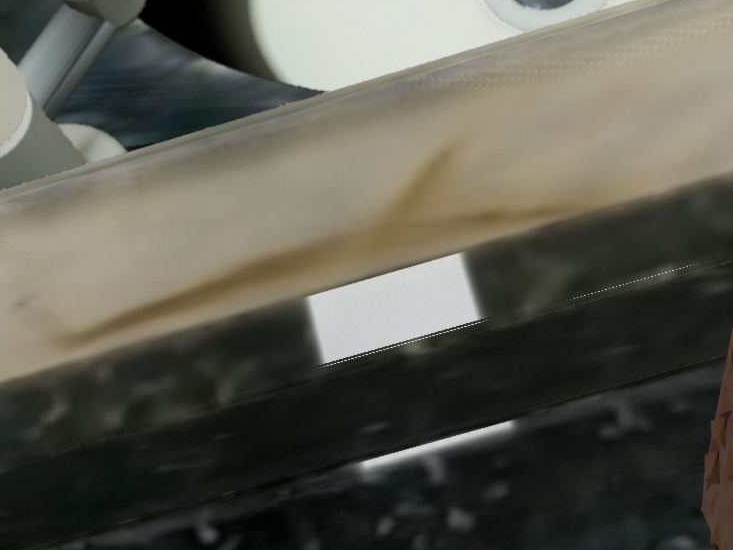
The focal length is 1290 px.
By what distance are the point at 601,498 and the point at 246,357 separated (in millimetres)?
114

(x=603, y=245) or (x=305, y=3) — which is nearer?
(x=305, y=3)

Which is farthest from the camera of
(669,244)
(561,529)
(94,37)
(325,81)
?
(561,529)

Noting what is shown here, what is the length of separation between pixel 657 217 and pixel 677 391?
8.6cm

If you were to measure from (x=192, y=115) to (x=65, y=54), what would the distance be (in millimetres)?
27

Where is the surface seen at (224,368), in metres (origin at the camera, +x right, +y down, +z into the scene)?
(-0.031, 0.020, 0.279)

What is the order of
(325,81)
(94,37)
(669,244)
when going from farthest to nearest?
1. (669,244)
2. (325,81)
3. (94,37)

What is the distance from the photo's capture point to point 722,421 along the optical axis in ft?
0.461

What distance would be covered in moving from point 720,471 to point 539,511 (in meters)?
0.202

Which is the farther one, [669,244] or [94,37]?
[669,244]

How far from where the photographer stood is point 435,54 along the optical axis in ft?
0.638

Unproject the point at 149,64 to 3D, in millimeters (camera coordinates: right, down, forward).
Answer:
(-30, -29, 178)

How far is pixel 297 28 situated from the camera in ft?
0.588

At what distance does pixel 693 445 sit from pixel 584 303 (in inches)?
3.42

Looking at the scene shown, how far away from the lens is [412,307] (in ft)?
0.907

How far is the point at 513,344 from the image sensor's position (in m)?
0.288

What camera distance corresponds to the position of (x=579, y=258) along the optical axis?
10.79 inches

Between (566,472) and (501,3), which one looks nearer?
(501,3)

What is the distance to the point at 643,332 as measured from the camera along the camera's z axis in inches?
11.97

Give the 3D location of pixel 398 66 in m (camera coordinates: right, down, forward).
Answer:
(0.005, -0.032, 0.195)

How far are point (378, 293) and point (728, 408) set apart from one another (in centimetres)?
14.6

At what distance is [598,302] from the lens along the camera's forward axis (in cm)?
27.5

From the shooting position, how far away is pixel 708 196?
0.900 ft
